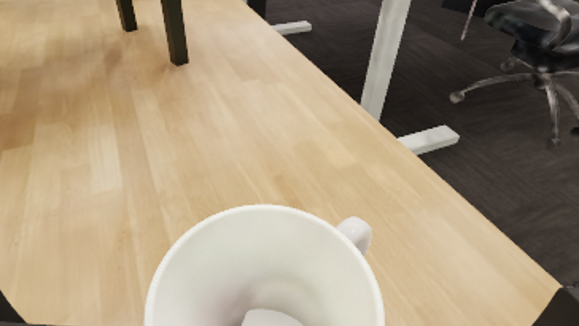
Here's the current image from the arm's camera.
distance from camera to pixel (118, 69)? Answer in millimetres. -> About 478 millimetres
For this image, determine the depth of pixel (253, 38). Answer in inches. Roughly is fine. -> About 23 inches
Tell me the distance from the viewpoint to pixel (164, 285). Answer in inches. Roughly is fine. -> About 5 inches
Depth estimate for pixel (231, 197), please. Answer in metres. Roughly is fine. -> About 0.32 metres
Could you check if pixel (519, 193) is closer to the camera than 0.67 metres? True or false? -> False
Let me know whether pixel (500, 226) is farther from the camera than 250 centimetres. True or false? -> False
